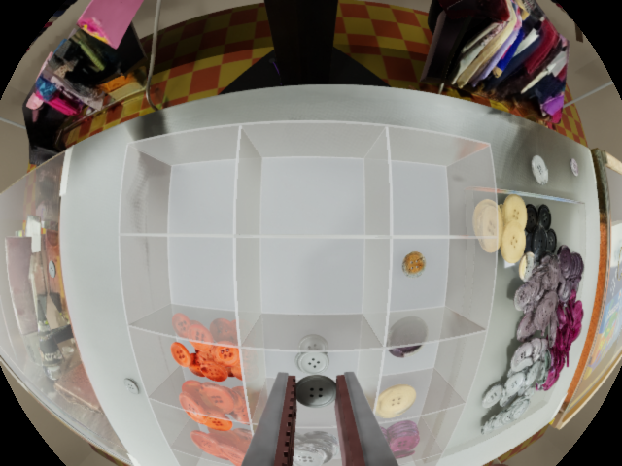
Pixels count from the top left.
- whats closer to the camera point (210,347) or point (285,384)
A. point (210,347)
B. point (285,384)
- B
- From the viewpoint of this shot, is point (325,25) under 900 mm away?
A. No
B. Yes
- B
- More than 260 mm between the camera and point (517,228)?
A. Yes
B. No
- B
- depth from camera for point (530,260)
A. 479 mm
B. 297 mm
C. 184 mm
D. 114 mm
- D
- what is distance of point (377,83) to the camera
A. 396 mm
B. 821 mm
- B
- What's the distance to point (339,68) from the camera position?
A. 2437 mm
B. 1415 mm
C. 4198 mm
D. 821 mm
- D
